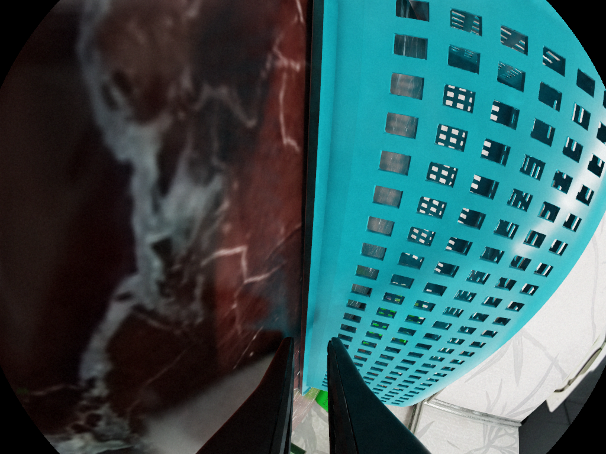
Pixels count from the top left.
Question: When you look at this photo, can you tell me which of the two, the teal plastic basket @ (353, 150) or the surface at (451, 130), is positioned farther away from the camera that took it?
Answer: The surface at (451, 130).

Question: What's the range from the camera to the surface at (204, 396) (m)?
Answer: 0.054 m.

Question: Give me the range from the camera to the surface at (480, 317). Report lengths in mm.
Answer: 120 mm.

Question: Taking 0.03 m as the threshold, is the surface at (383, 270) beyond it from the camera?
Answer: Yes.

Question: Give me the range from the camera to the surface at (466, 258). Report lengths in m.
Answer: 0.062 m.

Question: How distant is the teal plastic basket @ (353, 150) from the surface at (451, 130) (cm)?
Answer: 23.2 cm.

